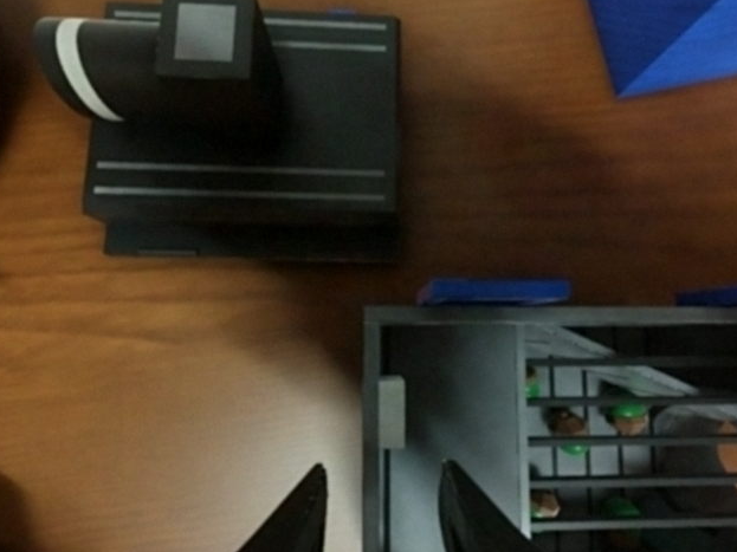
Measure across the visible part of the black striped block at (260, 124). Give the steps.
True size ≈ 13.2 cm
Edge pixels: (91, 121), (400, 127)
Size in pixels = √((400 - 91)² + (127 - 121)²) = 309 px
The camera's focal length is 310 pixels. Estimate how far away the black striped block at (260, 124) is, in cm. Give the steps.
Depth = focal length · true size / size in pixels = 310 · 13.2 / 309 = 13.2 cm
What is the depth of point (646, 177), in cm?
16.3
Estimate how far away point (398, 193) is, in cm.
13.4
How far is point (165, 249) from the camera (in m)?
0.139
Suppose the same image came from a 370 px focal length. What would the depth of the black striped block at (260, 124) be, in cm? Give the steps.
Depth = focal length · true size / size in pixels = 370 · 13.2 / 309 = 15.8 cm
